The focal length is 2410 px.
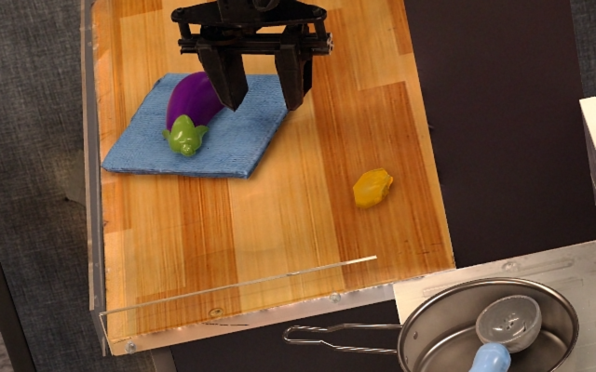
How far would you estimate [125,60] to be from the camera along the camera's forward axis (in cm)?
163.1

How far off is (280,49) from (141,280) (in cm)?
16.9

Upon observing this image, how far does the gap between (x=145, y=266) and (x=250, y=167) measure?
0.100 m

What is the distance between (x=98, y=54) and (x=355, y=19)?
0.584 feet

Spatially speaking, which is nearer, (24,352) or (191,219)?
(191,219)

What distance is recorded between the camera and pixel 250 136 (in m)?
1.517

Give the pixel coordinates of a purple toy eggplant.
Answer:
[202, 98]

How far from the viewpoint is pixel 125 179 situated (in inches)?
59.70

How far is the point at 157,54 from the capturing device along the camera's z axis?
1629 mm

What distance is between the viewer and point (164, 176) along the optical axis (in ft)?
4.956

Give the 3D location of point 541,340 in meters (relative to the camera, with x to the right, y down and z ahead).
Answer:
(0.132, 0.084, 1.311)

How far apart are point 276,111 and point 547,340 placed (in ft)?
0.984

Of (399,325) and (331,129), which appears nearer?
(399,325)

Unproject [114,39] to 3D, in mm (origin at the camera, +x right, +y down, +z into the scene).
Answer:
(-126, -101, 1656)

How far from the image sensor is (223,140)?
151.9 centimetres

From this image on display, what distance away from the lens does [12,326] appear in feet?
6.293

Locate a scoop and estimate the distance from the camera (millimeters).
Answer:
[508,325], 1317 millimeters

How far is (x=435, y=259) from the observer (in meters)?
1.389

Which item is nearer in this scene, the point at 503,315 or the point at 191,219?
the point at 503,315
